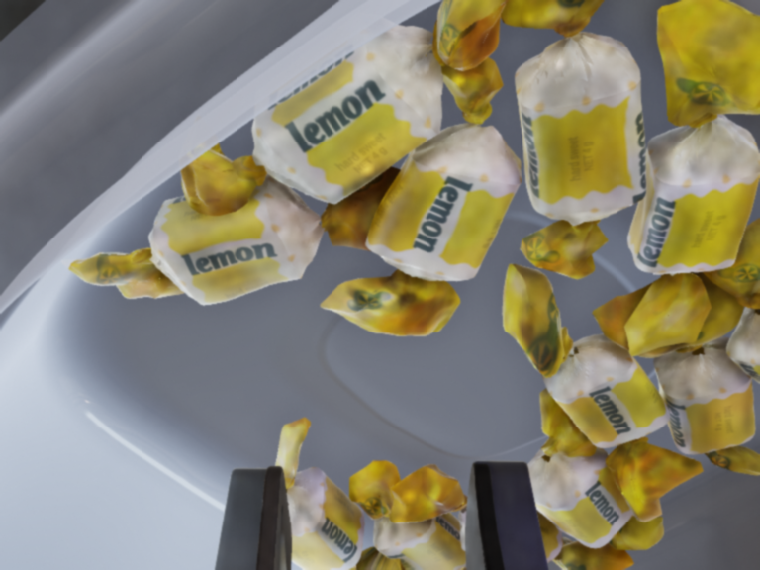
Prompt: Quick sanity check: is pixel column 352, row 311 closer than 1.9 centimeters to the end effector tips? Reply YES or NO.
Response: NO

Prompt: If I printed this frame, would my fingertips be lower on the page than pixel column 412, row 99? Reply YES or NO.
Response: YES

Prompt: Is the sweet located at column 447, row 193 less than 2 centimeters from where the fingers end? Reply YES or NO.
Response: NO

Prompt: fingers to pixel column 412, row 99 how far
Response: 5.7 centimeters

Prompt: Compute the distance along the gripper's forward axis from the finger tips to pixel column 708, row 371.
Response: 2.4 centimeters

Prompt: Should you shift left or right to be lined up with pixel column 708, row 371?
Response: right

